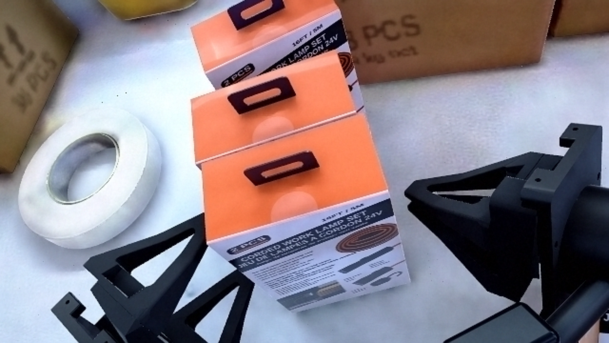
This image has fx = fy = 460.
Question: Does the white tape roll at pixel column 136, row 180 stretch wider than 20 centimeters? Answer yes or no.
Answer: no

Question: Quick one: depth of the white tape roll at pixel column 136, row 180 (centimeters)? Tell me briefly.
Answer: Estimated at 46.8 centimeters.

